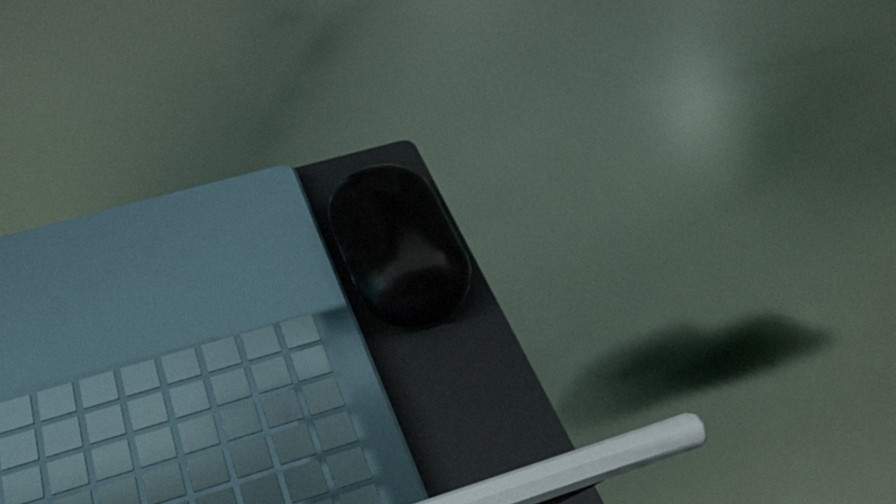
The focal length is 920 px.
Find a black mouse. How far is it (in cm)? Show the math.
Location: (366, 217)
Edges: (348, 267), (450, 223)
Size in pixels = sqrt((450 - 348)**2 + (267 - 223)**2) = 111 px
True size ~ 5.4 cm
Depth = focal length * true size / size in pixels = 920 * 5.4 / 111 = 44.8 cm
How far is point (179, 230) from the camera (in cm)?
46.6
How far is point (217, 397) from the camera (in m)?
0.407
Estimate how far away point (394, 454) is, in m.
0.390
